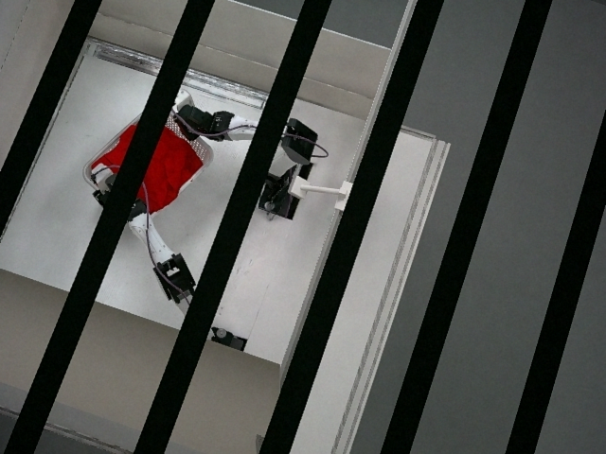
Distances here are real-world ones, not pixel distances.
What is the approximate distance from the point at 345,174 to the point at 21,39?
1.09m

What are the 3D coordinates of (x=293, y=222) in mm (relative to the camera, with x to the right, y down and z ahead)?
(-31, -13, 4625)

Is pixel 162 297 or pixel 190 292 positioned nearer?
pixel 190 292

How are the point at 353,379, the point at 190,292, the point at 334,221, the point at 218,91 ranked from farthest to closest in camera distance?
the point at 218,91, the point at 353,379, the point at 190,292, the point at 334,221

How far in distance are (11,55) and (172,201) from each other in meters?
0.71

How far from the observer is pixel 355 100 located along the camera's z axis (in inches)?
184.16

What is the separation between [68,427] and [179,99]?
40.73 inches

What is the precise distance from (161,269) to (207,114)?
517 mm

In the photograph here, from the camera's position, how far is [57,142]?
185.24 inches

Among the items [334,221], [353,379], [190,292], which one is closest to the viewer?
[334,221]

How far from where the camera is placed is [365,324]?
4518 mm

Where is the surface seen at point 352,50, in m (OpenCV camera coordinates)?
(0.145, -0.516, 4.340)

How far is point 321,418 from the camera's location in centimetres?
442.0

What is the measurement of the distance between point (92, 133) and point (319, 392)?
43.43 inches

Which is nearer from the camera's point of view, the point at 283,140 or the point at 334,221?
the point at 334,221

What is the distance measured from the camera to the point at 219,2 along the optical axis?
14.203 ft

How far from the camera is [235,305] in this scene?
453.2 centimetres

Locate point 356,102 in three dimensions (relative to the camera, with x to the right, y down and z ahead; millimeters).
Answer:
(169, -393, 4685)

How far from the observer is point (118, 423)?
399.2 centimetres

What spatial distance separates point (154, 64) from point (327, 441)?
4.439 ft

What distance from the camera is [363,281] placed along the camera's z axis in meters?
4.56

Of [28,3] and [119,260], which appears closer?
[28,3]

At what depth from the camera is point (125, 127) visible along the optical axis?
4.52 metres
